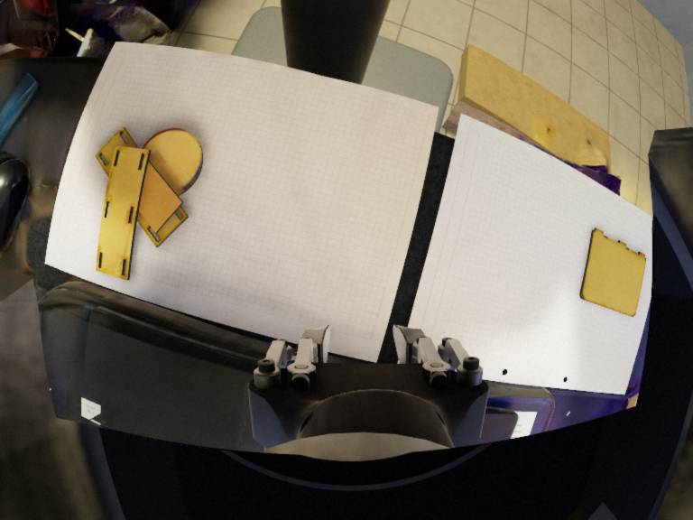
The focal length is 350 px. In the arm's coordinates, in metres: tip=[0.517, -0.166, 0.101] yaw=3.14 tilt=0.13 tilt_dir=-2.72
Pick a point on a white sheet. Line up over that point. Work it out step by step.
White sheet: at (498, 272)
Spot straight below the gripper: (357, 323)
Error right in the picture: about 0.120 m
Error up in the picture: about 0.036 m
Picture right, in the arm's axes = (cos(yaw), sin(yaw)) = (cos(3.14), sin(3.14)) = (-1.000, 0.002)
Picture up, in the arm's axes = (-sin(yaw), cos(yaw)) = (-0.002, -1.000)
Move = error right * picture right + error up * picture up = 0.120 * (-1.000, 0.002) + 0.036 * (-0.002, -1.000) = (-0.120, -0.036) m
Goal = tip + move = (0.517, -0.166) + (-0.120, -0.036) = (0.397, -0.202) m
Distance to move = sqrt((-0.120)^2 + (-0.036)^2) = 0.125 m
Lined up to begin with (within 0.02 m)? 0.125 >= 0.02, so no
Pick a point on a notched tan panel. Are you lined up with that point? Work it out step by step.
Notched tan panel: at (604, 266)
Spot straight below the gripper: (357, 323)
Error right in the picture: about 0.251 m
Error up in the picture: about 0.039 m
Picture right, in the arm's axes = (cos(yaw), sin(yaw)) = (cos(3.14), sin(3.14)) = (-1.000, 0.002)
Picture up, in the arm's axes = (-sin(yaw), cos(yaw)) = (-0.002, -1.000)
Move = error right * picture right + error up * picture up = 0.251 * (-1.000, 0.002) + 0.039 * (-0.002, -1.000) = (-0.251, -0.038) m
Goal = tip + move = (0.517, -0.166) + (-0.251, -0.038) = (0.266, -0.204) m
Distance to move = sqrt((-0.251)^2 + (-0.038)^2) = 0.254 m
Lined up (within 0.02 m)? 0.254 >= 0.02, so no
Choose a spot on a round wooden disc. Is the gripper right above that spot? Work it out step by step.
Round wooden disc: at (170, 158)
Spot straight below the gripper: (357, 323)
Error right in the picture: about -0.144 m
Error up in the picture: about 0.127 m
Picture right, in the arm's axes = (cos(yaw), sin(yaw)) = (cos(3.14), sin(3.14)) = (-1.000, 0.002)
Picture up, in the arm's axes = (-sin(yaw), cos(yaw)) = (-0.002, -1.000)
Move = error right * picture right + error up * picture up = -0.144 * (-1.000, 0.002) + 0.127 * (-0.002, -1.000) = (0.144, -0.127) m
Goal = tip + move = (0.517, -0.166) + (0.144, -0.127) = (0.661, -0.293) m
Distance to move = sqrt(0.144^2 + (-0.127)^2) = 0.192 m
Lined up (within 0.02 m)? 0.192 >= 0.02, so no
